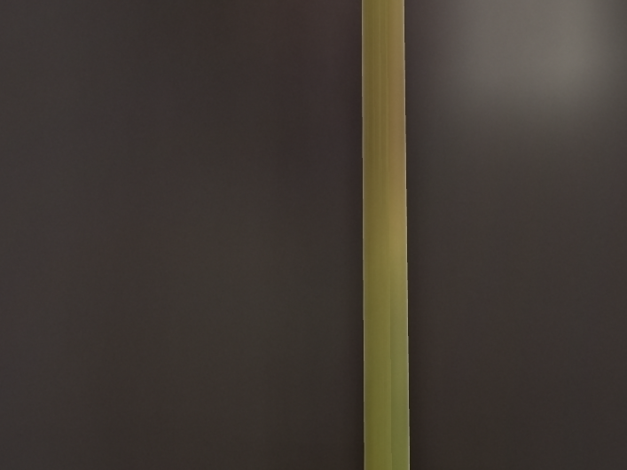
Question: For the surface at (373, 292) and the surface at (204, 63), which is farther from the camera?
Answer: the surface at (204, 63)

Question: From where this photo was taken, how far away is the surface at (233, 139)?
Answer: 0.15 m

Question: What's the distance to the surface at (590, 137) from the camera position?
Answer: 0.15 m

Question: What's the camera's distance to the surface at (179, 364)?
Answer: 0.14 m

